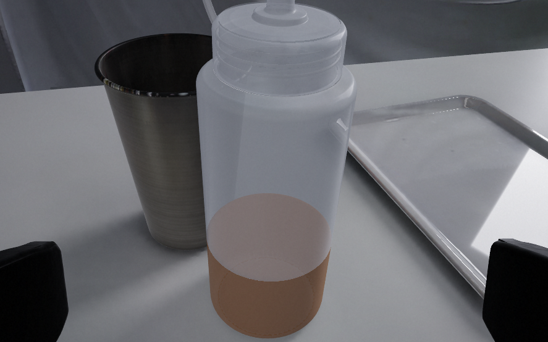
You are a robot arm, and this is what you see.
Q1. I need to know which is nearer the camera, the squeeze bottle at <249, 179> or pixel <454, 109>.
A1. The squeeze bottle at <249, 179>.

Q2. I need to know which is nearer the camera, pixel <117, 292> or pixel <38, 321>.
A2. Pixel <38, 321>.

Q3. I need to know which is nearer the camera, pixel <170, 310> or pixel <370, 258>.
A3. Pixel <170, 310>.

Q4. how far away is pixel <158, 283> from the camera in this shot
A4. Roughly 28.2 centimetres.

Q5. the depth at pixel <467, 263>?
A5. Roughly 29.6 centimetres.

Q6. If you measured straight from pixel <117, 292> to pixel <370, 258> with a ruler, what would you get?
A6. Roughly 16.6 centimetres.

